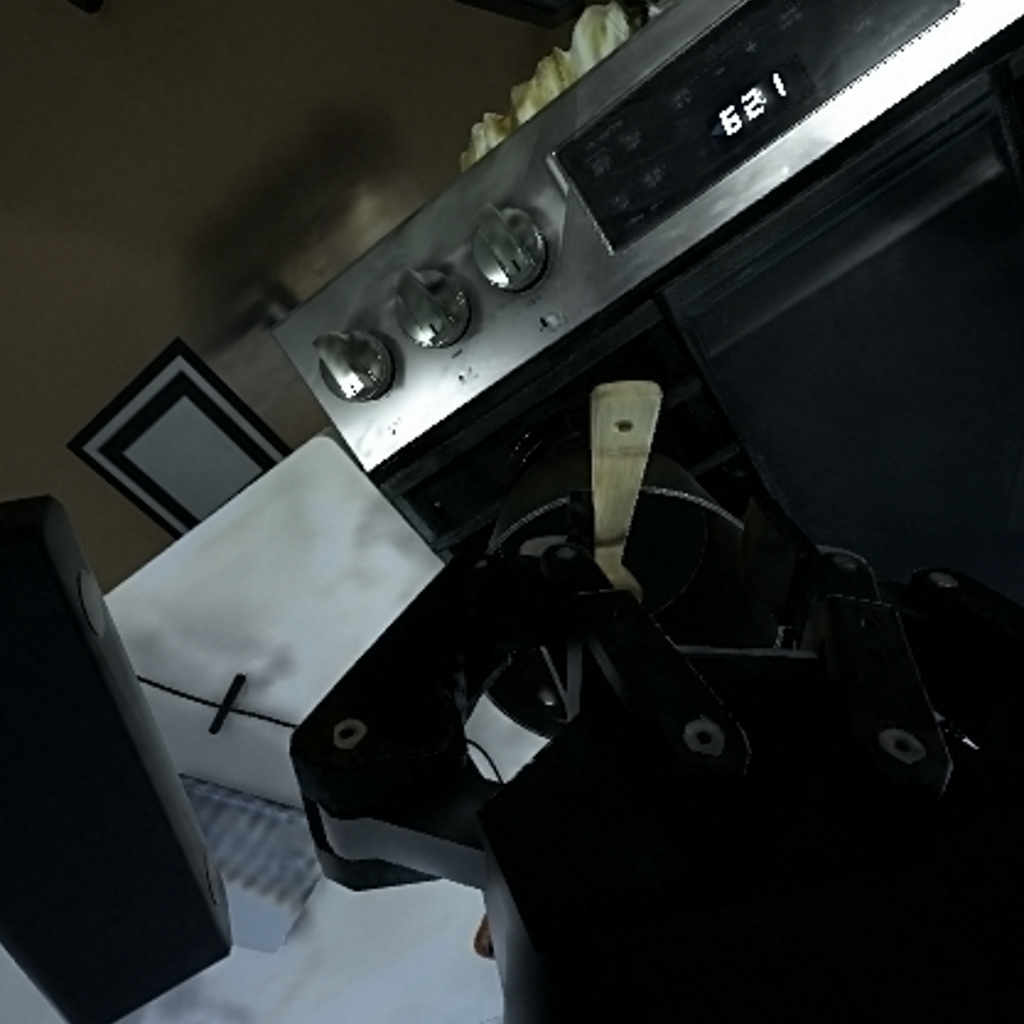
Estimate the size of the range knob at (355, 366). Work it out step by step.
Real span ≈ 5.3 cm
Opposite edges: (346, 331), (365, 402)
Span in pixels = √((365 - 346)² + (402 - 331)²) = 73 px
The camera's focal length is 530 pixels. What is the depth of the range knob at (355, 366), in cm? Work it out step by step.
Depth = focal length · real span / span in pixels = 530 · 5.3 / 73 = 38.5 cm
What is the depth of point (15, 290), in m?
1.217
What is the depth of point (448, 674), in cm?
10.0
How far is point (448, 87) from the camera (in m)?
1.083
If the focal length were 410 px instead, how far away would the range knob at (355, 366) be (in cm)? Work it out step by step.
Depth = focal length · real span / span in pixels = 410 · 5.3 / 73 = 29.8 cm
